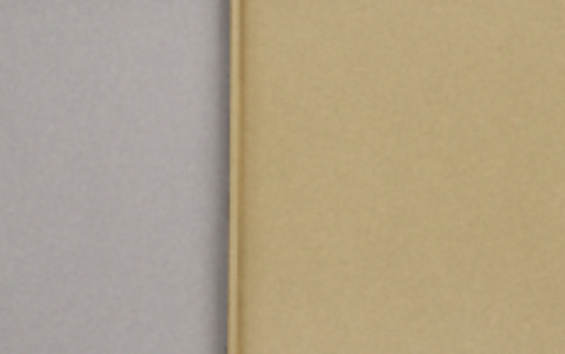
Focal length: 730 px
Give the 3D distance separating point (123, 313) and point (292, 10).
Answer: Roughly 155 millimeters
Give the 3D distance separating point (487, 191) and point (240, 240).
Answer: Roughly 112 millimeters
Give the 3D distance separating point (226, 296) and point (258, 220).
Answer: Roughly 37 millimeters
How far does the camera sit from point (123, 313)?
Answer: Roughly 325 millimeters
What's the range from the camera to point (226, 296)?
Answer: Roughly 328 millimeters
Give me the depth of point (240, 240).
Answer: Roughly 319 millimeters
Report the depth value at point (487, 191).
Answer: Roughly 333 millimeters
